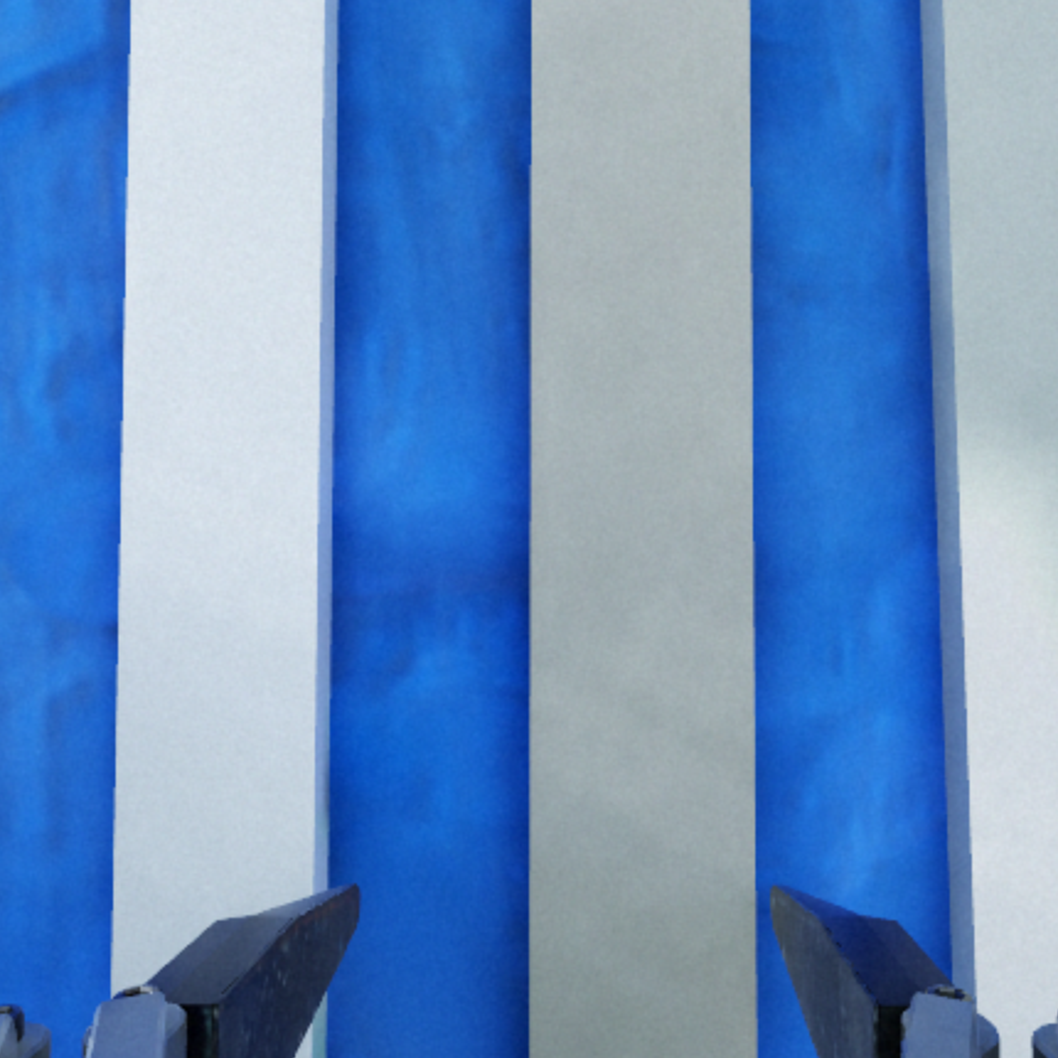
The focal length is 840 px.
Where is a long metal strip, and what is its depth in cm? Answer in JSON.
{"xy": [663, 485], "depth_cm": 19.1}
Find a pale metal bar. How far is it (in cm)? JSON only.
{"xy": [1046, 719], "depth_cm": 19.1}
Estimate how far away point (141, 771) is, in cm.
19.4
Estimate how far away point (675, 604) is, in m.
0.19
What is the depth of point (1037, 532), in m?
0.19
